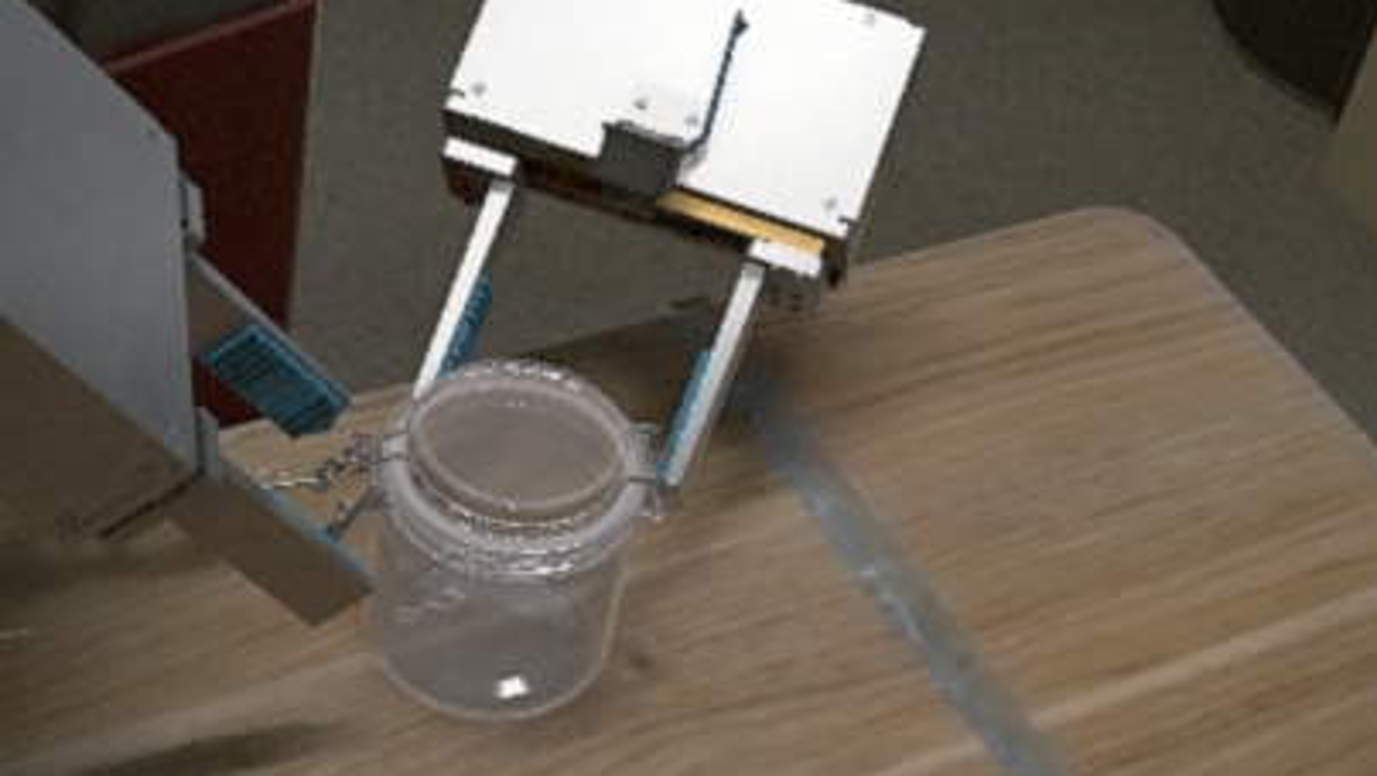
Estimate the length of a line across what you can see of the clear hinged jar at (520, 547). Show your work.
Actual size ≈ 10.8 cm
Endpoints: (419, 390), (599, 669)
Size in the image = √((599 − 419)² + (669 − 390)²) = 332 px
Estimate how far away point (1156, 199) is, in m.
2.628
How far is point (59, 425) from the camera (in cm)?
69.8
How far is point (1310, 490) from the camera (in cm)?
101.9
